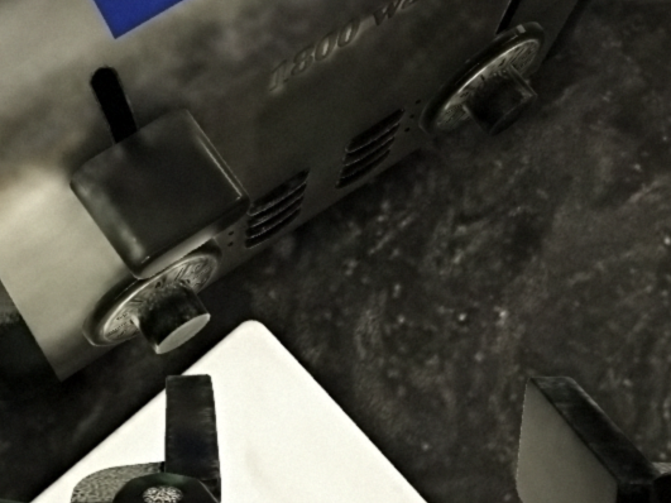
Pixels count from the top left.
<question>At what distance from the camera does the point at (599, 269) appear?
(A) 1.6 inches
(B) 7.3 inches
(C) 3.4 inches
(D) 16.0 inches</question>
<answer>(D)</answer>
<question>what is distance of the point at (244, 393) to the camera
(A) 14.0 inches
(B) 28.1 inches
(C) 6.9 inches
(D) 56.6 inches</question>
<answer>(A)</answer>
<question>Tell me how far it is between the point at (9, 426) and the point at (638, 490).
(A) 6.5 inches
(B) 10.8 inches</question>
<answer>(B)</answer>
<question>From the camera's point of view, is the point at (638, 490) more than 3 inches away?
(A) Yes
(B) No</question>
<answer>(A)</answer>
